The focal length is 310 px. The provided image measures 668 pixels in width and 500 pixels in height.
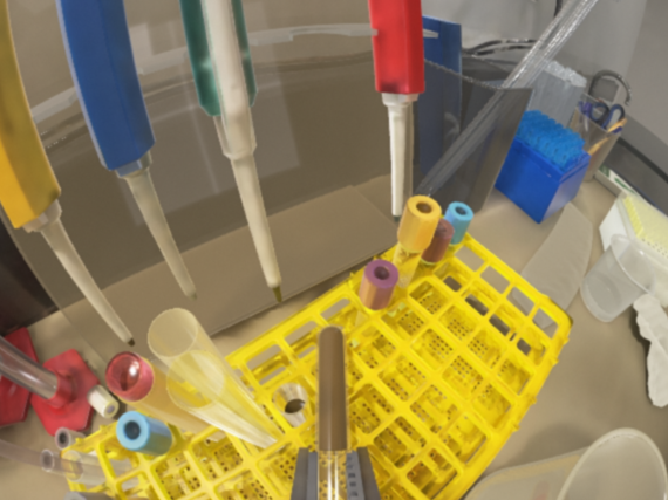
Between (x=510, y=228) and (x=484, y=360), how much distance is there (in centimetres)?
15.5

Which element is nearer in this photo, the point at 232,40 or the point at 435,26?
the point at 232,40

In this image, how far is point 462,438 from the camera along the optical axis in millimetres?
124

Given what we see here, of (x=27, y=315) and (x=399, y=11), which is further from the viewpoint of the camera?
(x=27, y=315)

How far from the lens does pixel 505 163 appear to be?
295mm

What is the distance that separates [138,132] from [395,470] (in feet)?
0.511

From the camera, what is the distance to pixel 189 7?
0.077 m

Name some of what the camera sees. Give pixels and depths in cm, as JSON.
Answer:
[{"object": "green pipette", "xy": [216, 66], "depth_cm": 8.8}, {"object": "blue pipette", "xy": [101, 59], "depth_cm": 6.3}, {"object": "red pipette", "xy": [400, 22], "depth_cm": 11.6}, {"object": "yellow tube rack", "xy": [467, 442], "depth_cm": 12.2}]

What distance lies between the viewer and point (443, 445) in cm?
9.8

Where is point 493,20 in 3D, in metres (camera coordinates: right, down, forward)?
(0.218, -0.305, 0.287)

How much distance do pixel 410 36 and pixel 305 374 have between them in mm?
163

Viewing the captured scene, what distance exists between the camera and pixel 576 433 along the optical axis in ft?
0.469

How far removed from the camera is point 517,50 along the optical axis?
0.355 meters

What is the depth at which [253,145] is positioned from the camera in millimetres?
120

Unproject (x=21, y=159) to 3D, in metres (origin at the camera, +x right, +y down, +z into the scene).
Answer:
(-0.108, -0.032, 0.062)

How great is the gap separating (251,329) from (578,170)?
379mm

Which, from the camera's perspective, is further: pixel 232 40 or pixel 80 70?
pixel 232 40

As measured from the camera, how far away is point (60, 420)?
0.414 ft
